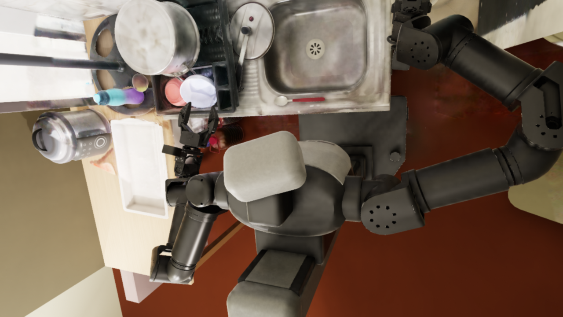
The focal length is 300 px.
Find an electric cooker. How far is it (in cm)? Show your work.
Location: (84, 122)
Opposite edges: (82, 109), (93, 156)
Span in the image = sqrt((93 - 82)**2 + (156 - 109)**2) = 48 px
Physical span ~ 24.3 cm
Distance = focal length * physical span / span in the image = 300 * 24.3 / 48 = 151.9 cm
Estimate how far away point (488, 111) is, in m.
1.640
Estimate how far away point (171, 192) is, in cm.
104.6
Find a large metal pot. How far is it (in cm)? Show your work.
Location: (177, 42)
Opposite edges: (151, 75), (162, 1)
Span in the image = sqrt((162 - 151)**2 + (75 - 1)**2) = 75 px
Physical span ~ 25.7 cm
Distance = focal length * physical span / span in the image = 300 * 25.7 / 75 = 102.8 cm
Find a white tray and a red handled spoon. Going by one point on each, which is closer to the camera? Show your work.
White tray: pixel (137, 196), depth ~ 165.4 cm
Red handled spoon: pixel (284, 101), depth ~ 118.4 cm
Depths: 118.4 < 165.4
Closer to the camera: red handled spoon
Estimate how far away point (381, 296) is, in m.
2.137
